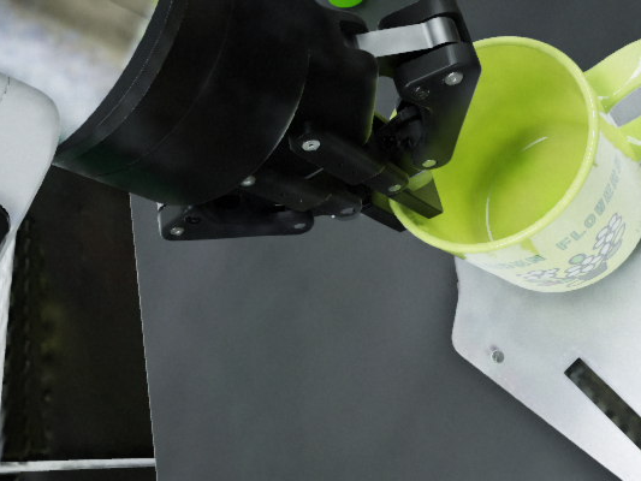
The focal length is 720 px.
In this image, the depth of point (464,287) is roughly fifteen inches.
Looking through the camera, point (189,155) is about seven inches away.
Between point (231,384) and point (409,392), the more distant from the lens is point (231,384).
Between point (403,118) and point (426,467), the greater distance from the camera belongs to point (426,467).
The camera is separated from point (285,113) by seven inches.
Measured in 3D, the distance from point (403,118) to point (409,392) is eight inches.
